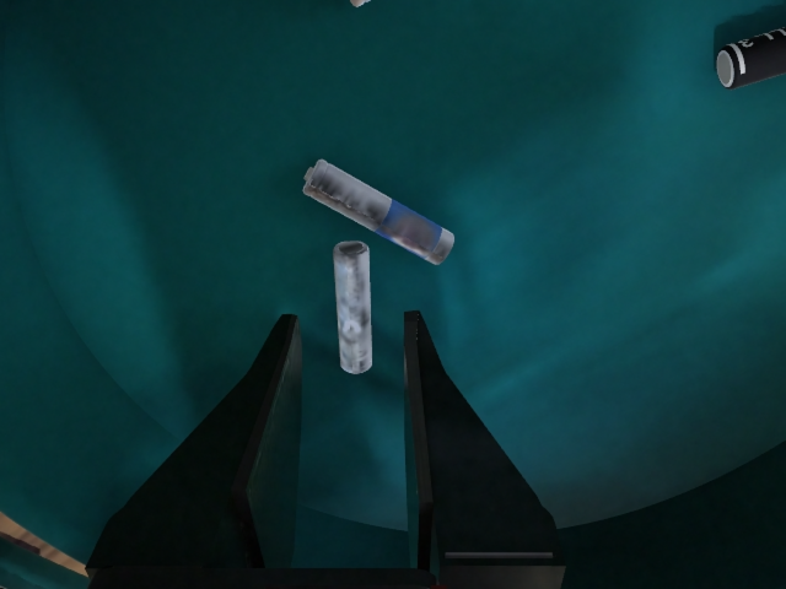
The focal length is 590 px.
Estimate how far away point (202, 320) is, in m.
0.19
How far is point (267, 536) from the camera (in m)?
0.13
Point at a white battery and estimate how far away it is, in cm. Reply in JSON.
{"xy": [348, 284], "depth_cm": 17.0}
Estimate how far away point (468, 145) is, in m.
0.16
